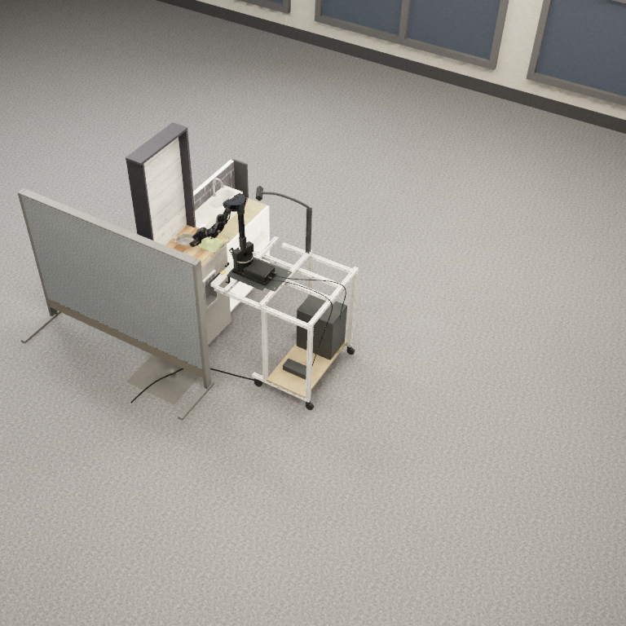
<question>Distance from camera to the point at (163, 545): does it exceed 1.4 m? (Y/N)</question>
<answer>Y</answer>
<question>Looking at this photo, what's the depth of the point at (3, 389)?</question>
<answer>4.22 m</answer>
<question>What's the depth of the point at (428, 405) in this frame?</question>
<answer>4.21 m</answer>
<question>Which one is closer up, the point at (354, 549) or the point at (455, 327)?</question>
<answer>the point at (354, 549)</answer>
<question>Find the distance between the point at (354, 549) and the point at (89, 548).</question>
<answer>1.14 m</answer>
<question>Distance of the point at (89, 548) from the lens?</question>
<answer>3.58 m</answer>
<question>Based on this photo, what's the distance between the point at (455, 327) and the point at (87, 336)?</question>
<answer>2.00 m</answer>
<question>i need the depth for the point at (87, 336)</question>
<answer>4.50 m</answer>
